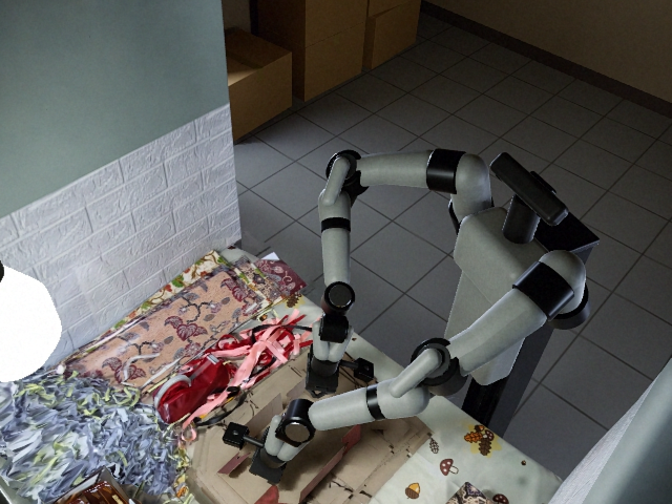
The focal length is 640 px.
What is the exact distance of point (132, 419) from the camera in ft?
4.574

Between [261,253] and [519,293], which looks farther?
[261,253]

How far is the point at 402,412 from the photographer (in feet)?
3.589

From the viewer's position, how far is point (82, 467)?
1285mm

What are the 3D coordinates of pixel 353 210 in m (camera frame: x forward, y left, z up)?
(3.172, -0.086, 0.207)

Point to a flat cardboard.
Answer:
(372, 453)

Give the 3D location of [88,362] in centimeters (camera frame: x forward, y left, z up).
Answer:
(154.2, 60.0, -26.9)

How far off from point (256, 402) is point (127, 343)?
36.7cm

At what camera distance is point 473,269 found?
1288mm

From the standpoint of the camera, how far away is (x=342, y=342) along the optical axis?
1.307m

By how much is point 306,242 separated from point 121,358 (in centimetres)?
151.5

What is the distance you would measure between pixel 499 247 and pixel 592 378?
1577 mm

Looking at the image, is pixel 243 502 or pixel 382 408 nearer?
pixel 382 408

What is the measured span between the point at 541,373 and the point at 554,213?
160.7 cm

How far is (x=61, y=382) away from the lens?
1452 mm

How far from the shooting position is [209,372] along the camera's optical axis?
150.1cm

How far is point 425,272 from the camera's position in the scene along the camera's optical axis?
289.6cm

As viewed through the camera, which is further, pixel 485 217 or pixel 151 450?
pixel 151 450
